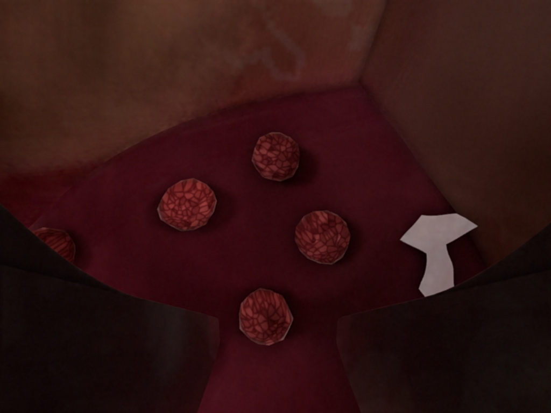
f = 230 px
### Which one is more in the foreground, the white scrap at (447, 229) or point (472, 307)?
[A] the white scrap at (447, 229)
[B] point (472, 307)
[B] point (472, 307)

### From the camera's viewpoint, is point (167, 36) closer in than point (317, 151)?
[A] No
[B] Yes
[B] Yes

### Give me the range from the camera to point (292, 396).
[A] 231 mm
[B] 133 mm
[B] 133 mm

